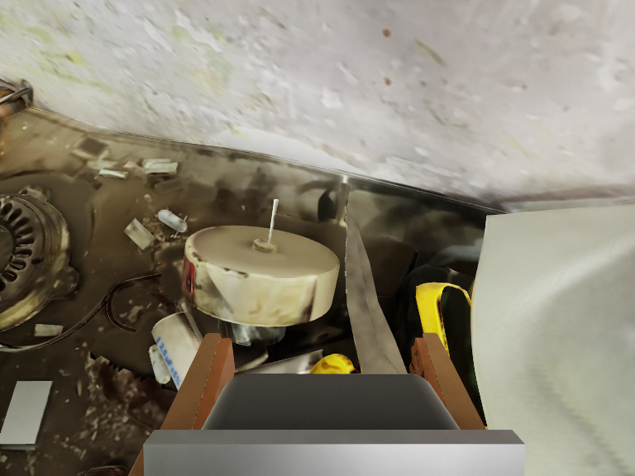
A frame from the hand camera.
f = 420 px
- Does the cream-white cylinder at (251,283) fall at a range of less than 10 centimetres from the camera? (Y/N)
= N.
- Does the slotted motor housing at (47,239) fall at a range of less than 19 centimetres from the camera? (Y/N)
= N.
- Does the yellow handled scissors at (358,281) fall at a range of less than 20 centimetres from the camera? (Y/N)
= N.
- Does the point at (327,357) fall at a range of less than 10 centimetres from the camera? (Y/N)
= N.
- Does the point at (183,369) fall at a range of less than 68 centimetres from the camera? (Y/N)
= Y.
- Does the point at (408,77) fall at a range of less than 10 centimetres from the camera? (Y/N)
= N.
